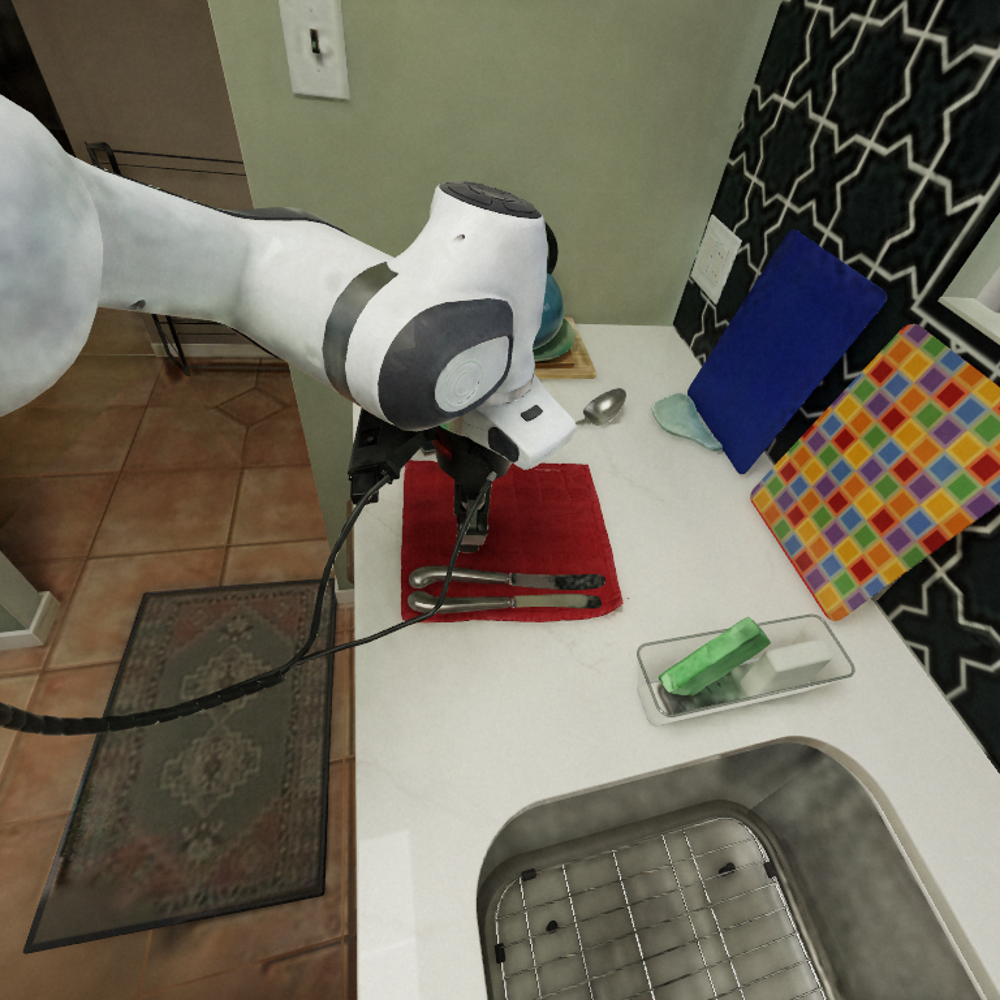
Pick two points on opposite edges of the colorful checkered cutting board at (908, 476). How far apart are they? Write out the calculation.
Physical size: about 22.7 cm
Edges: (845, 390), (953, 537)
Apparent size = sqrt((953 - 845)^2 + (537 - 390)^2) = 182 px
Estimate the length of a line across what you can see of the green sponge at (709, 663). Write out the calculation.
Physical size: about 10.2 cm
Edges: (667, 691), (761, 629)
Apparent size = sqrt((761 - 667)^2 + (691 - 629)^2) = 113 px
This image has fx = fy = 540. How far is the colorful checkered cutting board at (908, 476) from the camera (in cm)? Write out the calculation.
Distance from the camera = focal length * physical size / apparent size = 540 * 22.7 / 182 = 67.4 cm
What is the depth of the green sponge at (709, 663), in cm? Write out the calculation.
Distance from the camera = focal length * physical size / apparent size = 540 * 10.2 / 113 = 48.7 cm
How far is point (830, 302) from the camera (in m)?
0.75
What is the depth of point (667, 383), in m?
1.02
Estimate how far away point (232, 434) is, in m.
1.99
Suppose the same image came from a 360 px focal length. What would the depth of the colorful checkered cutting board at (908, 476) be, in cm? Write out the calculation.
Distance from the camera = focal length * physical size / apparent size = 360 * 22.7 / 182 = 44.9 cm
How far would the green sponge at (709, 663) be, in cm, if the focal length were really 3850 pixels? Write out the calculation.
Distance from the camera = focal length * physical size / apparent size = 3850 * 10.2 / 113 = 347.5 cm
